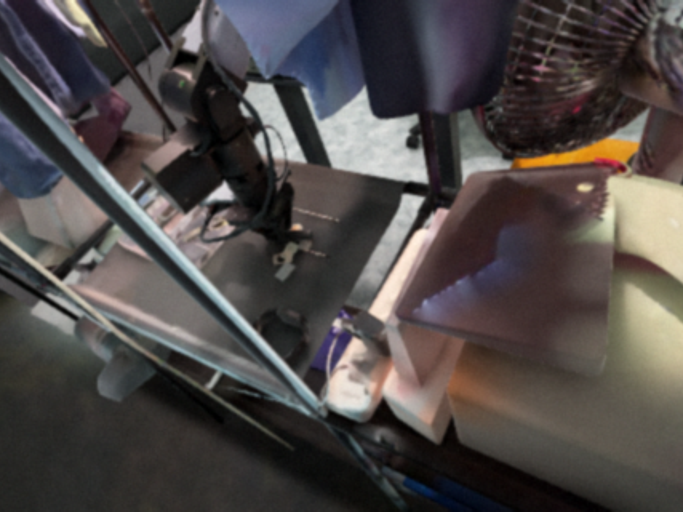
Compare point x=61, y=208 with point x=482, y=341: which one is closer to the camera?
Point x=482, y=341 is closer.
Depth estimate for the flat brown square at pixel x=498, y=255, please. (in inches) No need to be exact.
The flat brown square at pixel x=498, y=255 sits about 14 in away.
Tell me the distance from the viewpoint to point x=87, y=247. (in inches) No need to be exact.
Approximately 31 in.
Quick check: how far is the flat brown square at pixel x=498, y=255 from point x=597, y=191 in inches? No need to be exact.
Looks like 4 in.
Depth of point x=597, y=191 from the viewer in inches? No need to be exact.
14 in.
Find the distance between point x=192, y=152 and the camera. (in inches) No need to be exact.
About 20 in from the camera.
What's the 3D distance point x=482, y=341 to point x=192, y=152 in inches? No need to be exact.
Straight line: 14 in.
